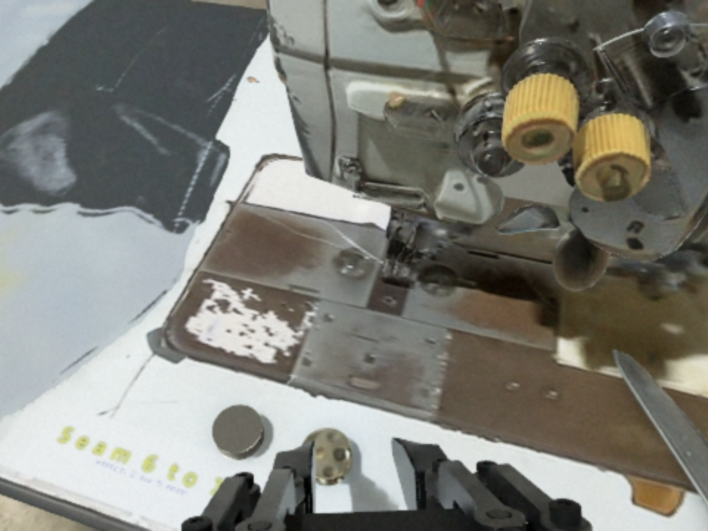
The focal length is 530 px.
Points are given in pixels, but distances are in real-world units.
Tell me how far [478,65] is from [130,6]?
525mm

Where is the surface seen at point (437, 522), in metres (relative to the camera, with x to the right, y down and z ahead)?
(0.020, 0.062, 0.129)

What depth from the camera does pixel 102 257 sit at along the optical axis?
0.324 m

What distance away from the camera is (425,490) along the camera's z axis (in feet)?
0.551

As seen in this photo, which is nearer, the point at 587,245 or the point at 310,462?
the point at 310,462

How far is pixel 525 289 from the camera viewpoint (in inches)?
12.74

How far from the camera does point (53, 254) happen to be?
32.0 cm

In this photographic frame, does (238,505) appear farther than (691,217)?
No

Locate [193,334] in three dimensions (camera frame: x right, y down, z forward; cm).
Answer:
(-9.2, 3.9, 30.0)

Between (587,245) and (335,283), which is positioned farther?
(335,283)

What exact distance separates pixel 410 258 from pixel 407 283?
17 millimetres

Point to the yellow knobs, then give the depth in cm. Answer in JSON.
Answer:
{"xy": [542, 129], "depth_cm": 15.0}

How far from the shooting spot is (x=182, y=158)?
15.69 inches

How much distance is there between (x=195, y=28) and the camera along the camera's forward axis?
53.2cm

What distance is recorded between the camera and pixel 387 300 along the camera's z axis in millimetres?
318

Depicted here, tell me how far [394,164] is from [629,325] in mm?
170

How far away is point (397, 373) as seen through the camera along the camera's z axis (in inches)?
11.25

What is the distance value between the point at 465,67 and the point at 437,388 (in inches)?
6.35
